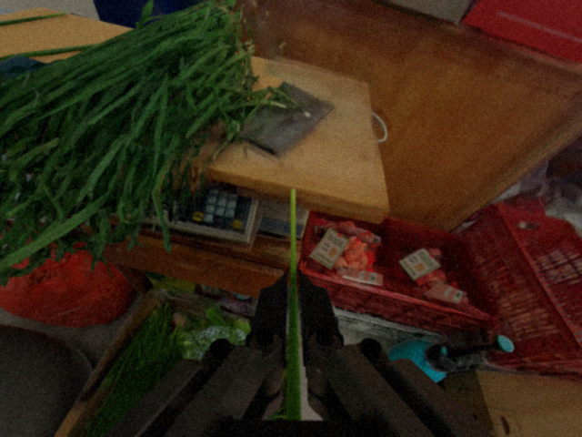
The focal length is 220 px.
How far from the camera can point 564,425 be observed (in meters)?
0.596

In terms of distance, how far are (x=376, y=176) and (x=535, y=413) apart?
0.881 meters

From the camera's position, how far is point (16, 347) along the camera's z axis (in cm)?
52.7

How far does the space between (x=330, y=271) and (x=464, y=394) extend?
0.584m

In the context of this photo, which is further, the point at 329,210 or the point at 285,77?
the point at 285,77

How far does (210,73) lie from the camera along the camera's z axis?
10.31 inches

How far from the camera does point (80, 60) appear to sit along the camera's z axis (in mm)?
205

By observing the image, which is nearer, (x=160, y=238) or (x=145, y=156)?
(x=145, y=156)

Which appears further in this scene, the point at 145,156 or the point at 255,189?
the point at 255,189

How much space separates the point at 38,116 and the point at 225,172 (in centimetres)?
14.0

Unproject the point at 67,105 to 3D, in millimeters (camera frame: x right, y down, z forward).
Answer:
(-157, -80, 158)

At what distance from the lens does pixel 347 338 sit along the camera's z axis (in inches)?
36.52

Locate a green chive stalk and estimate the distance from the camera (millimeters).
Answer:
(292, 399), 110 millimeters

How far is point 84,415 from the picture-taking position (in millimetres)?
496

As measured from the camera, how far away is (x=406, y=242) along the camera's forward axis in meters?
0.994

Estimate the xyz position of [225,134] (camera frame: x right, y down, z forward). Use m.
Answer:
(-0.078, -0.100, 0.266)

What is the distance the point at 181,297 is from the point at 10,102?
0.597 metres

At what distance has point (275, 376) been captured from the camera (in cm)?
6.8
